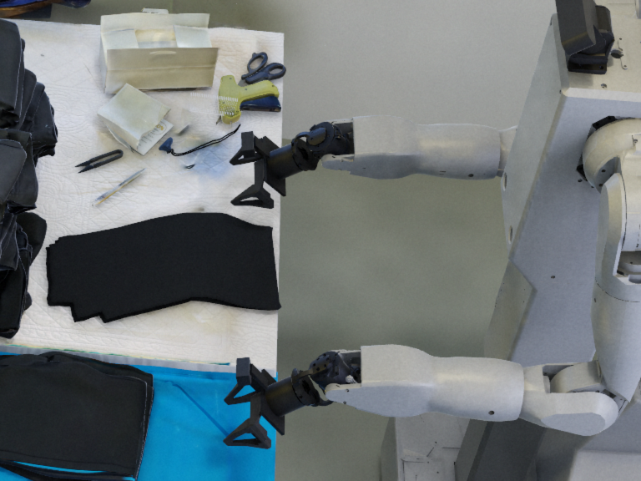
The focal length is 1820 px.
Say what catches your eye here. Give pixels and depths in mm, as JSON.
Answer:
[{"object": "open white cardboard box", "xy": [122, 55], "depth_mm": 3635}, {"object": "yellow-green tagging gun", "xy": [229, 98], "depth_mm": 3729}]

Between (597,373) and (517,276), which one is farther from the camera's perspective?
(517,276)

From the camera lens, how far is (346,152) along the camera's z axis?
133.59 inches

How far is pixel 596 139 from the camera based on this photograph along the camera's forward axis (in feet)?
9.380

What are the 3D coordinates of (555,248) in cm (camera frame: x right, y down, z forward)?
(39.8, 1.3, 309.0)

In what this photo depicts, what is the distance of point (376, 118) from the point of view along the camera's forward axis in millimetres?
3391

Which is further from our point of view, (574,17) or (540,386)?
(540,386)

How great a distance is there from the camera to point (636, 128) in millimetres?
2831

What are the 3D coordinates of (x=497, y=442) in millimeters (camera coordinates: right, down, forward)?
(350, 400, 3614)

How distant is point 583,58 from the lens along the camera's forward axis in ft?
9.251

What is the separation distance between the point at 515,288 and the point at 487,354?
248mm

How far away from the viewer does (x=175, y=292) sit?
3.409m

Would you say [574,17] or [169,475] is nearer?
[574,17]

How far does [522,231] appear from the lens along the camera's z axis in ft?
10.020

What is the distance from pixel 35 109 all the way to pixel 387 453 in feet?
3.729

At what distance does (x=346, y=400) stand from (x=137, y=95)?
949 millimetres

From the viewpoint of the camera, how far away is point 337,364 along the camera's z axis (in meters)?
3.034

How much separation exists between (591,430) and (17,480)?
0.993 meters
